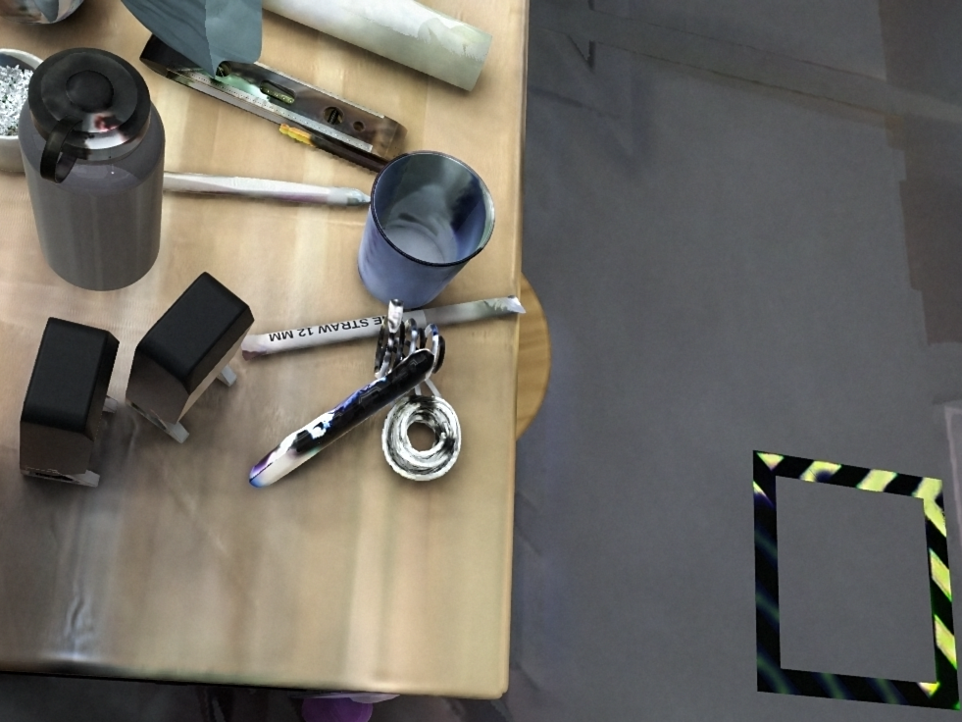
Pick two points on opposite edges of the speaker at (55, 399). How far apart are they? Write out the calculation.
Actual size: about 4.7 cm
Opposite edges: (26, 392), (101, 411)
Size in the image = sqrt((101 - 26)^2 + (411 - 392)^2) = 77 px
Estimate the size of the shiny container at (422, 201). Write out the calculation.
Actual size: about 13.4 cm
Opposite edges: (361, 281), (471, 168)
Size in the image = sqrt((471 - 361)^2 + (281 - 168)^2) = 158 px
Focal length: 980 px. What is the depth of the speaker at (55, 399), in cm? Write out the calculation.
Depth = focal length * actual size / size in the image = 980 * 4.7 / 77 = 59.8 cm
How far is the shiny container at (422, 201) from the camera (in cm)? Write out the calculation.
Depth = focal length * actual size / size in the image = 980 * 13.4 / 158 = 83.1 cm
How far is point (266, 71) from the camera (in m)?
0.866
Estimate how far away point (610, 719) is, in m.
1.811
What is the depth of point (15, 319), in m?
0.760
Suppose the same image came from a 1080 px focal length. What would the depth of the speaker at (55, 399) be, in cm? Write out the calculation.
Depth = focal length * actual size / size in the image = 1080 * 4.7 / 77 = 65.9 cm
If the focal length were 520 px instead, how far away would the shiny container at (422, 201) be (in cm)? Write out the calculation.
Depth = focal length * actual size / size in the image = 520 * 13.4 / 158 = 44.1 cm
